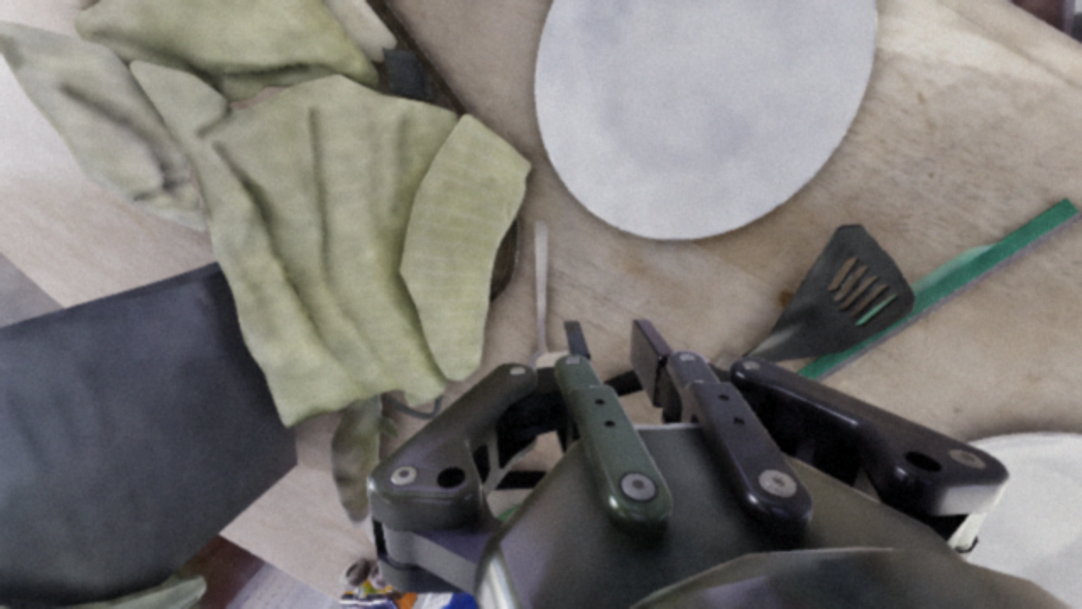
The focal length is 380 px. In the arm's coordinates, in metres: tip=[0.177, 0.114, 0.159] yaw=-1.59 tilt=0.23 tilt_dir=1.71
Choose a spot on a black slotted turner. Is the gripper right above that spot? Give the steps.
Black slotted turner: pixel (798, 339)
Where the gripper would land: (611, 271)
Offset right in the image ≈ 0.119 m
Offset up in the image ≈ -0.032 m
Image right, in the arm's axes = (cos(yaw), sin(yaw)) = (cos(-1.59), sin(-1.59)) = (-0.019, -1.000)
Image up, in the arm's axes = (-sin(yaw), cos(yaw)) = (1.000, -0.019)
Move = offset right × image right + offset up × image up = 0.119 × (-0.019, -1.000) + (-0.032) × (1.000, -0.019) = (-0.034, -0.118) m
Target = tip + move = (0.177, 0.114) + (-0.034, -0.118) = (0.143, -0.004) m
Distance to move = √((-0.034)² + (-0.118)²) = 0.123 m
Lined up (within 0.02 m)? 0.123 ≥ 0.02, so no
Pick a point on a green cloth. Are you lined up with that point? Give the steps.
Green cloth: pixel (364, 251)
Where the gripper would land: (611, 271)
Offset right in the image ≈ -0.147 m
Offset up in the image ≈ 0.023 m
Image right, in the arm's axes = (cos(yaw), sin(yaw)) = (cos(-1.59), sin(-1.59)) = (-0.019, -1.000)
Image up, in the arm's axes = (-sin(yaw), cos(yaw)) = (1.000, -0.019)
Move = offset right × image right + offset up × image up = -0.147 × (-0.019, -1.000) + 0.023 × (1.000, -0.019) = (0.026, 0.147) m
Target = tip + move = (0.177, 0.114) + (0.026, 0.147) = (0.203, 0.261) m
Distance to move = √(0.026² + 0.147²) = 0.149 m
Lined up (within 0.02 m)? 0.149 ≥ 0.02, so no
